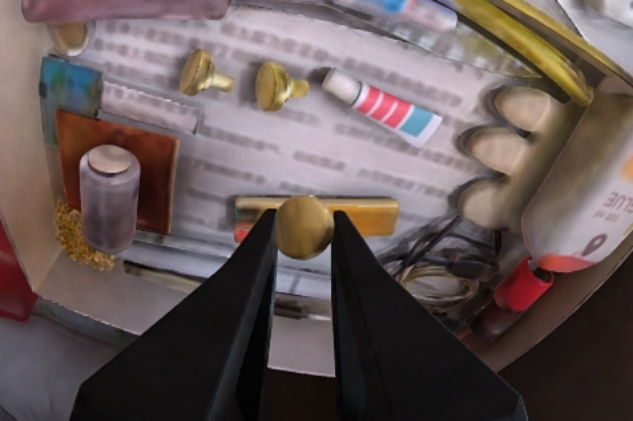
Operator: Is the target, the white glue bottle at pixel (623, 153), left or right of where the fingers are?
Robot: Right, that's it.
